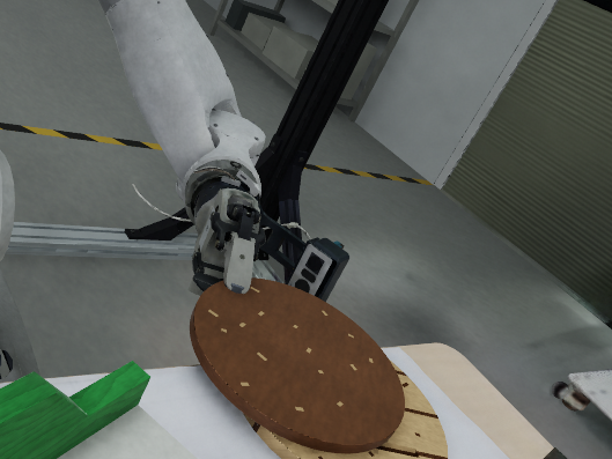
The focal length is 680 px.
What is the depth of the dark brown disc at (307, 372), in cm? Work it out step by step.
True size: about 16.5 cm
Opposite edges: (198, 299), (394, 431)
Size in pixels = sqrt((394 - 198)^2 + (431 - 299)^2) = 236 px
Distance = focal length * true size / size in pixels = 680 * 16.5 / 236 = 47.5 cm
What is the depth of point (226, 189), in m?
0.621
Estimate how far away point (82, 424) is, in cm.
27.6
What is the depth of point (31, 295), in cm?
149.3
